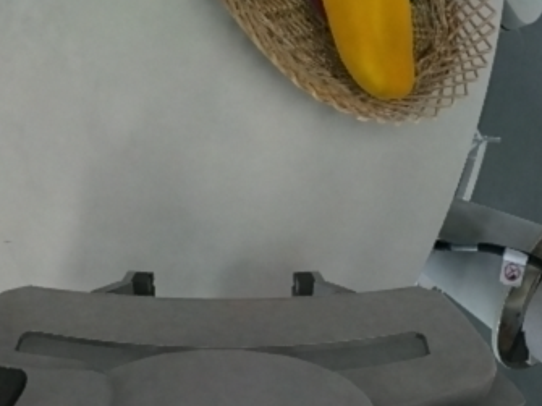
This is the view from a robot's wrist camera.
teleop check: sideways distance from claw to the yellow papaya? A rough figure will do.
10 centimeters to the right.
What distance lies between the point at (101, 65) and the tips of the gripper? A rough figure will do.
21 centimeters.
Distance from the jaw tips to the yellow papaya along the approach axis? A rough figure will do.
4 centimeters.
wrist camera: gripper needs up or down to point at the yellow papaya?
Up.
